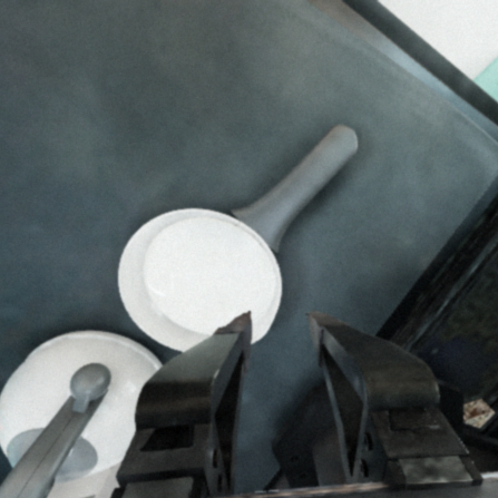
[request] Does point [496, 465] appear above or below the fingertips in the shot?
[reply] Below
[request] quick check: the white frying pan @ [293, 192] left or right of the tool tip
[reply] Right
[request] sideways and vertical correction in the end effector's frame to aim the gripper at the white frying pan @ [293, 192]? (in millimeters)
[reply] Right 12 millimeters and up 62 millimeters
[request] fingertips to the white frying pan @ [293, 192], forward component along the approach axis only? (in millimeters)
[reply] 52 millimeters
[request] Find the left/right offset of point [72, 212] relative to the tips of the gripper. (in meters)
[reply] Left 0.147 meters
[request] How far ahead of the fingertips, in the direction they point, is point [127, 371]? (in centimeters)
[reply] 4.0 centimeters
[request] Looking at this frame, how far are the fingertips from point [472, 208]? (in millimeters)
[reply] 197 millimeters
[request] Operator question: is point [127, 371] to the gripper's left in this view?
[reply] Yes
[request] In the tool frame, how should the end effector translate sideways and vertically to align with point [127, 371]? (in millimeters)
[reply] Left 119 millimeters and down 75 millimeters
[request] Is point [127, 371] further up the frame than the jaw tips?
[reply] No
